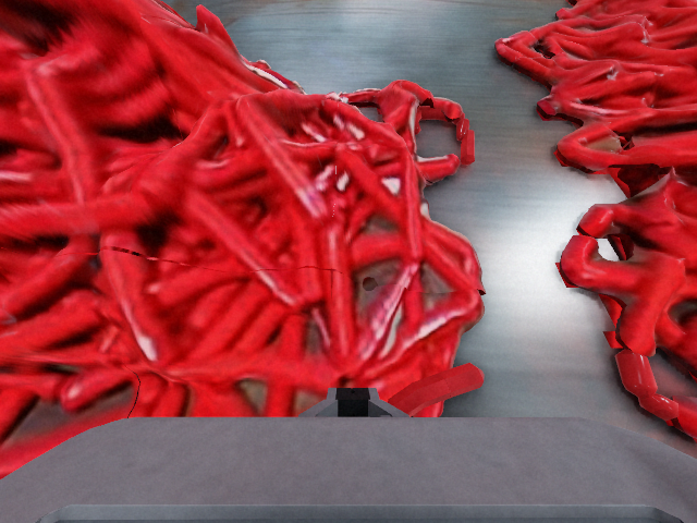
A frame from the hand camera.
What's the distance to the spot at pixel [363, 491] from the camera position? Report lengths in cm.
5.7
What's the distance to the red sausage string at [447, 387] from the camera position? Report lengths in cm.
14.5
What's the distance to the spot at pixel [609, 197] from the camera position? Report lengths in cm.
23.6
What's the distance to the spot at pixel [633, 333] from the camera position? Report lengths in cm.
16.1
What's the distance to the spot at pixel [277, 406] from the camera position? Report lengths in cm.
14.1
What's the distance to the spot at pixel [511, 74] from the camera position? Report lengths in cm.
34.5
